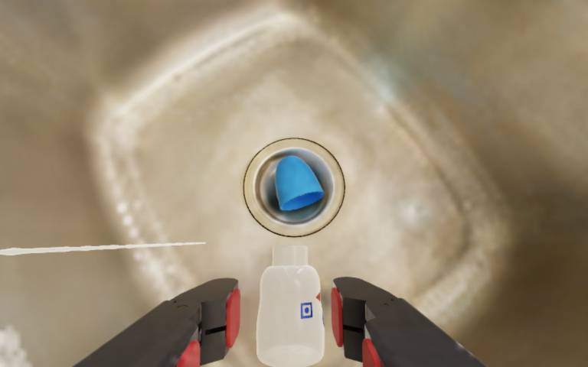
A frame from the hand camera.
### Which object, the clear plastic bottle seen at x=280, y=328 or the point at x=324, y=27, has more distance to the camera?
the point at x=324, y=27

### Could you work out the distance between the point at x=473, y=19 and the clear plastic bottle seen at x=280, y=328?
28.1 cm

### How far is the point at x=398, y=285 located from the point at x=73, y=223?
29.7 cm

### Give the depth of the point at x=499, y=167 relative to the camera.
23.6 cm

### Give the depth of the point at x=398, y=285 relative to the camera.
25.3 cm

